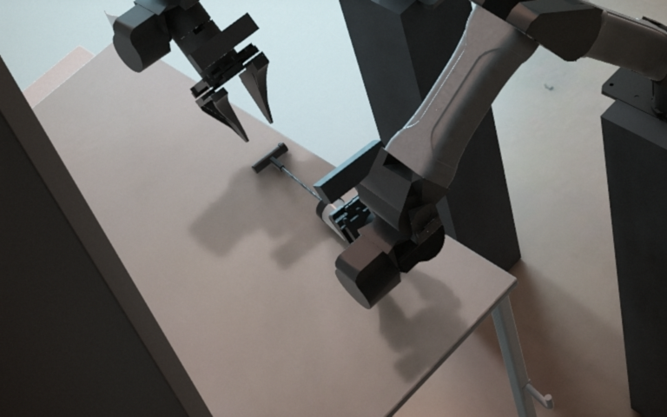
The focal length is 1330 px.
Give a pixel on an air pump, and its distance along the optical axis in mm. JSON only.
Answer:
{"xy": [321, 212], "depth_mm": 1687}

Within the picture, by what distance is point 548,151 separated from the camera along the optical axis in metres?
2.70

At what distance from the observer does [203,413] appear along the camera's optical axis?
4.099 ft

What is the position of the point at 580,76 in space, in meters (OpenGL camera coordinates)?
(0.522, 0.278, -2.807)

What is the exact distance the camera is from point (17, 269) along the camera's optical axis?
3.266 feet

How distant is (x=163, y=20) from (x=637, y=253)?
0.76m

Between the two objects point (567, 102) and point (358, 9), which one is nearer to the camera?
point (358, 9)

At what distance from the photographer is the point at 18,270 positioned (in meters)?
1.00

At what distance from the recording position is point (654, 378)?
2.15 metres

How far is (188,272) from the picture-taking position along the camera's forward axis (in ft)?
5.63

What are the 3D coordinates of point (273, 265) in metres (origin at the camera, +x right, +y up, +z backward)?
(-0.077, -0.072, -1.691)

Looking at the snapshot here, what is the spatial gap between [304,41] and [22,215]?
2.13m

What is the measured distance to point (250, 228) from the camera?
1737mm

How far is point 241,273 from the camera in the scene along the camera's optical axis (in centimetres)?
169.5

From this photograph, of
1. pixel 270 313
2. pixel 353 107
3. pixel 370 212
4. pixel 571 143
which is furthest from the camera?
pixel 353 107

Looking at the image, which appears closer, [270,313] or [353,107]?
[270,313]

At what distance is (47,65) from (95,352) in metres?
2.22

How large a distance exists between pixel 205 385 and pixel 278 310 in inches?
5.11
